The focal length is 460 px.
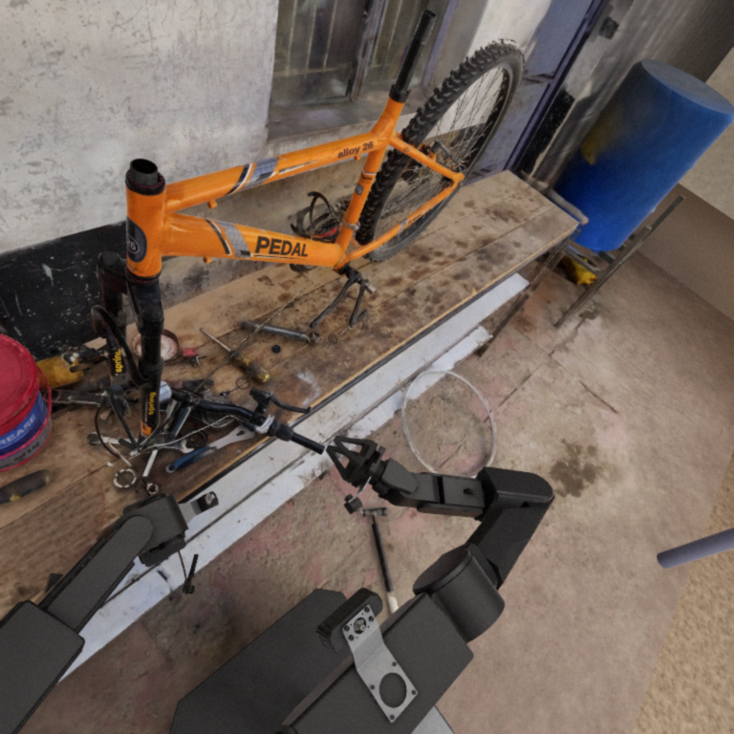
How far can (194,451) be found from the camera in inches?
38.68

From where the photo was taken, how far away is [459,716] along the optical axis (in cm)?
166.3

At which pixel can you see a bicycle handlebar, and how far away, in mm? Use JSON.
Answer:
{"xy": [168, 391], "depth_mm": 927}

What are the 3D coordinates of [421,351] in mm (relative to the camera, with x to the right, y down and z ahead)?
(224, -64, 1877)

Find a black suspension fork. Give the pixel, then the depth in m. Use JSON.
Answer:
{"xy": [113, 297], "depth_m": 0.695}

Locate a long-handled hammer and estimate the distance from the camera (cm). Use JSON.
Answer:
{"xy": [387, 575], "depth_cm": 184.4}

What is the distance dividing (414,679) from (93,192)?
3.340ft

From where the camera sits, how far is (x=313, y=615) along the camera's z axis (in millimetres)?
1488

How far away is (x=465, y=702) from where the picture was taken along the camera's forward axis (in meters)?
1.693

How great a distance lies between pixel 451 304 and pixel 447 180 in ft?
1.272

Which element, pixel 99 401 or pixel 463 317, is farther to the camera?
pixel 463 317

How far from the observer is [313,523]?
1916 millimetres

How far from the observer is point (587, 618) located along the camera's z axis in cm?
201.2

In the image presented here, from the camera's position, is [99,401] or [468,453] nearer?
[99,401]

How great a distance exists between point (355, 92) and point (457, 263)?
2.098 feet

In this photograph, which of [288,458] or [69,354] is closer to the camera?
[69,354]

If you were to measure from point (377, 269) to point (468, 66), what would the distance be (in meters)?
0.637

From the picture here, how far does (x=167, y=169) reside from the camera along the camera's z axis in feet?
3.231

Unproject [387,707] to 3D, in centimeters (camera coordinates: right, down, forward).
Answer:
(2.8, 45.9, 62.2)

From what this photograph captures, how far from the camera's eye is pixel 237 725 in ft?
4.194
